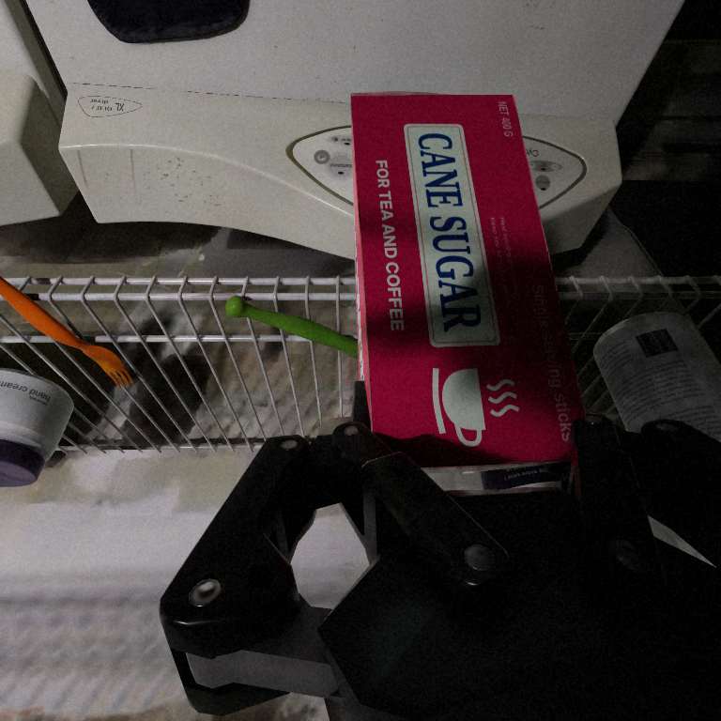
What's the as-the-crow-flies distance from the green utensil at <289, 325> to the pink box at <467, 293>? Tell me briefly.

214 millimeters or so.

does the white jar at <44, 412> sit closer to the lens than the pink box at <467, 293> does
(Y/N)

N

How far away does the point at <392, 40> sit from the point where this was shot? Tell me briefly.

The camera is 437 millimeters from the point at <392, 40>.

